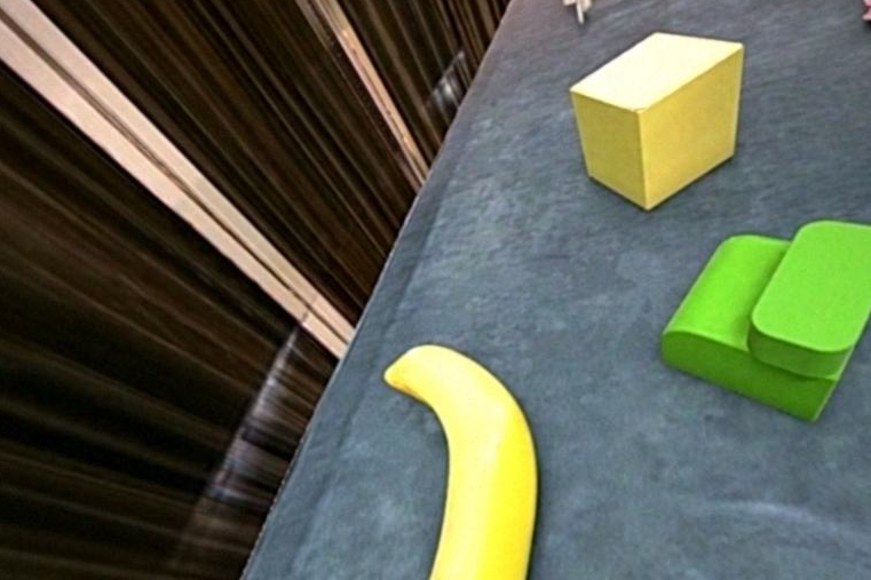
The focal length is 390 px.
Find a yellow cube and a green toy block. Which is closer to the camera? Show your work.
Yellow cube: pixel (639, 135), depth ≈ 22.9 cm
Green toy block: pixel (771, 307), depth ≈ 14.2 cm
Comparison: 14.2 < 22.9
Closer to the camera: green toy block
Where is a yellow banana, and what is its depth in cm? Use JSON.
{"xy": [493, 539], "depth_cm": 15.1}
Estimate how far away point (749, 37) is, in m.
0.348
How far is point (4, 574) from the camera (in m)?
0.312
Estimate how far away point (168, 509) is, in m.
0.425
